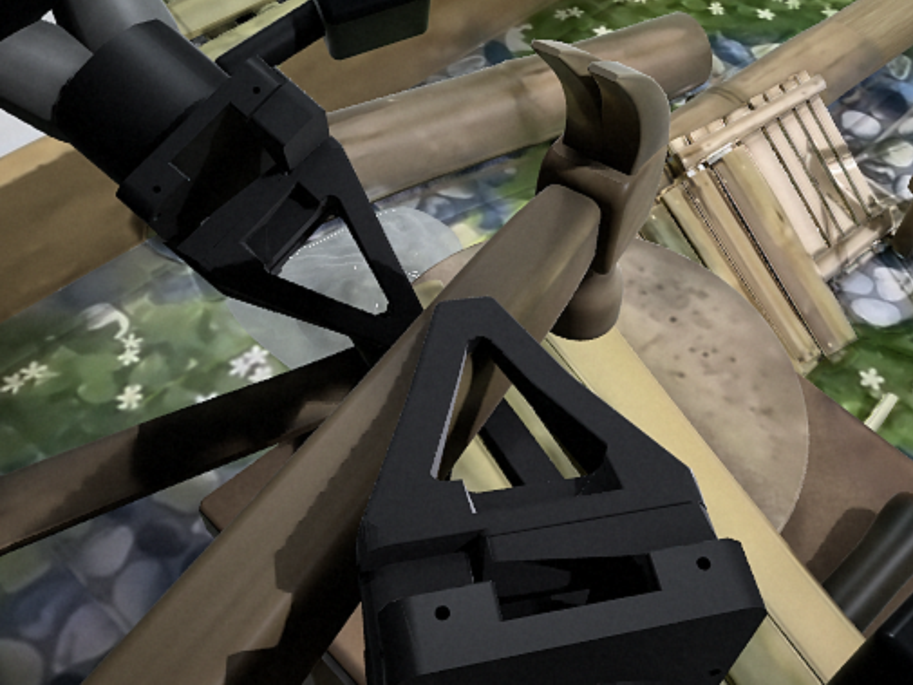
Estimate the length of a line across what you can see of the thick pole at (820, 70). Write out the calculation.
True size ≈ 8.2 cm
Edges: (799, 33), (838, 99)
Size in the image = √((838 - 799)² + (99 - 33)²) = 77 px
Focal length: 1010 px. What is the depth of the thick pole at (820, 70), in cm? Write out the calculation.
Depth = focal length · true size / size in the image = 1010 · 8.2 / 77 = 107.6 cm
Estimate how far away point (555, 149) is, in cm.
28.3
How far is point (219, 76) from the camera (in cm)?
36.2
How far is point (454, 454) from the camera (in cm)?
24.8
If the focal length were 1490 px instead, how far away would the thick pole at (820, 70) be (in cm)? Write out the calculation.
Depth = focal length · true size / size in the image = 1490 · 8.2 / 77 = 158.7 cm
